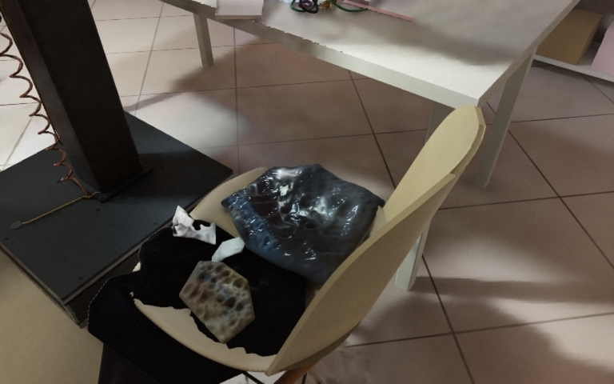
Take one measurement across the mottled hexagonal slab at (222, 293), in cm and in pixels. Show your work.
Physical size ≈ 10.0 cm
Opposite edges: (197, 316), (242, 276)
Size in the image = √((242 − 197)² + (316 − 276)²) = 60 px
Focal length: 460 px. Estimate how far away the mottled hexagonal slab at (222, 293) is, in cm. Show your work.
Depth = focal length × physical size ÷ size in the image = 460 × 10.0 ÷ 60 = 76.7 cm
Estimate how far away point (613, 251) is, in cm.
144.1
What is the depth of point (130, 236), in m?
1.16
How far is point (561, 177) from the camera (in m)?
1.70
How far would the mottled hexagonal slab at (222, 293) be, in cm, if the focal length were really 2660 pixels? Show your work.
Depth = focal length × physical size ÷ size in the image = 2660 × 10.0 ÷ 60 = 443.3 cm
